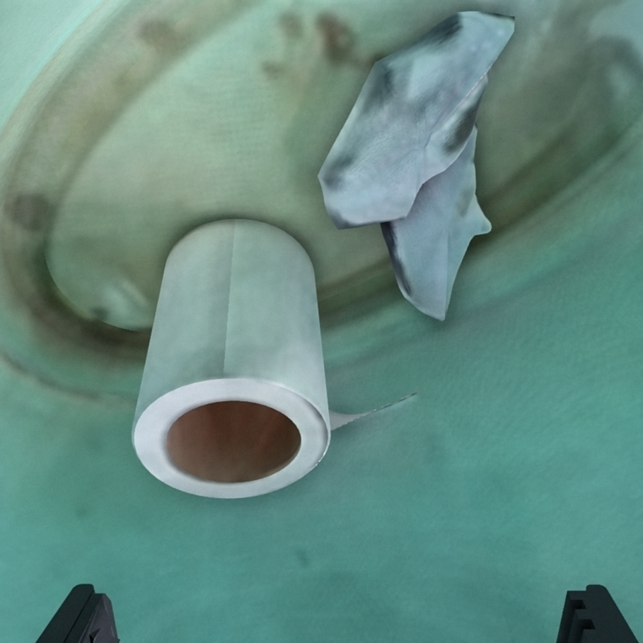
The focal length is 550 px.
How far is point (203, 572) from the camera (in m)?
0.234
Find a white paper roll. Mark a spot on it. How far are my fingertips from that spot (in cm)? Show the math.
Where the fingertips would meet: pixel (340, 620), depth ≈ 10.1 cm
White paper roll: pixel (262, 371), depth ≈ 17.8 cm
Ahead = object depth - fingertip depth = 17.8 - 10.1 = 7.7 cm
Right of the fingertips ≈ -2.8 cm
Down from the fingertips ≈ -4.5 cm
Straight-line distance = √(ahead² + right² + down²) = √(7.7² + (-2.8)² + (-4.5)²) = 9.3 cm
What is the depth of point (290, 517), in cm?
24.3
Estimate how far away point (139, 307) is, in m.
0.273
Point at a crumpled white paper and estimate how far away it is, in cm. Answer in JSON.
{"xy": [410, 97], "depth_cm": 18.6}
